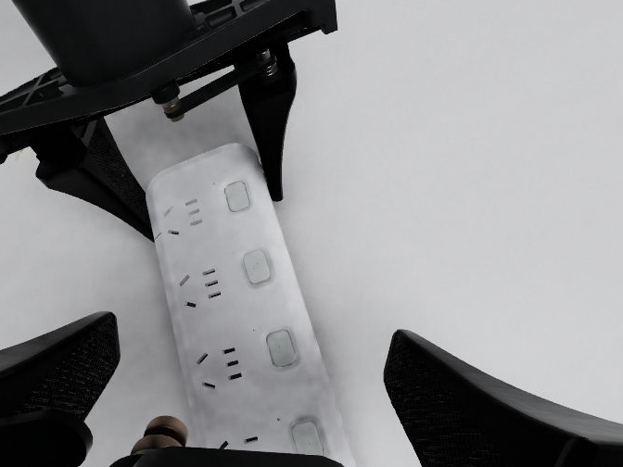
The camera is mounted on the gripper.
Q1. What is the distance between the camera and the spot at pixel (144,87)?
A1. approximately 12.2 centimeters

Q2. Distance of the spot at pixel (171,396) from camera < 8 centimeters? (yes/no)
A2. no

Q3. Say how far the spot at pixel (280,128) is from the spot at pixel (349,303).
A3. approximately 9.7 centimeters

